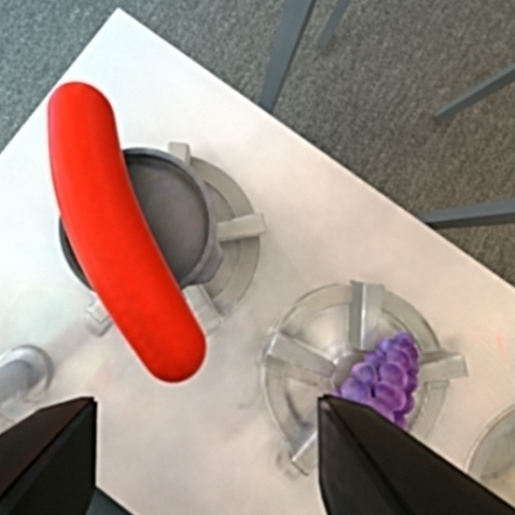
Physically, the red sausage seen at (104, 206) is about 103 mm in length.
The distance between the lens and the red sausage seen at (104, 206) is 87 mm.
